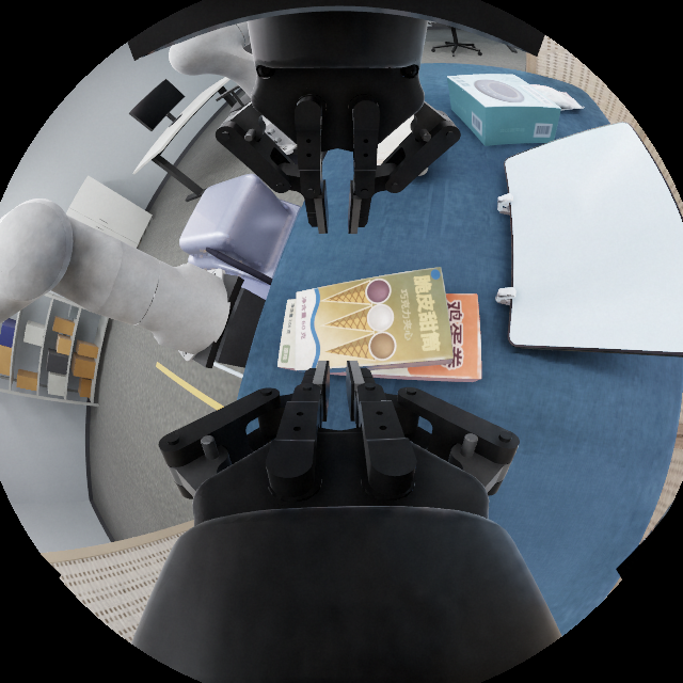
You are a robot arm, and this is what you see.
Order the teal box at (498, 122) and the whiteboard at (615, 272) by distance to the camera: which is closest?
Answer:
the whiteboard
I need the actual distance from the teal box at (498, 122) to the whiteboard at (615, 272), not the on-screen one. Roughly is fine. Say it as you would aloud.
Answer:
thirty-three centimetres
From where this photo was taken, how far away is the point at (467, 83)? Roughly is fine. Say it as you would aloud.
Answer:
twenty-five centimetres
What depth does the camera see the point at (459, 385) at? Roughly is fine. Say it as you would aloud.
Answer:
twenty-seven centimetres
